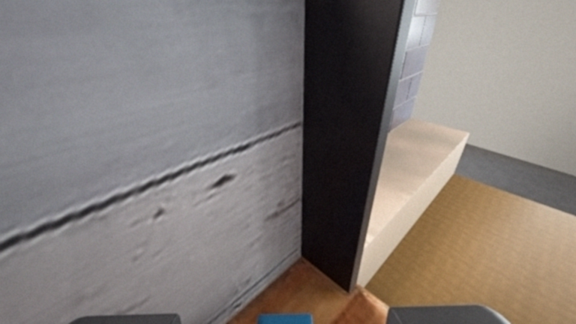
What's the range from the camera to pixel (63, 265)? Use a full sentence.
From where the picture was taken, pixel (63, 265) is about 0.087 meters away.

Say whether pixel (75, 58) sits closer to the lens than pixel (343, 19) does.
yes

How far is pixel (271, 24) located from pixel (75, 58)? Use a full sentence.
Measured in 3D, the distance from pixel (271, 24) to pixel (75, 58) is 0.073 meters.

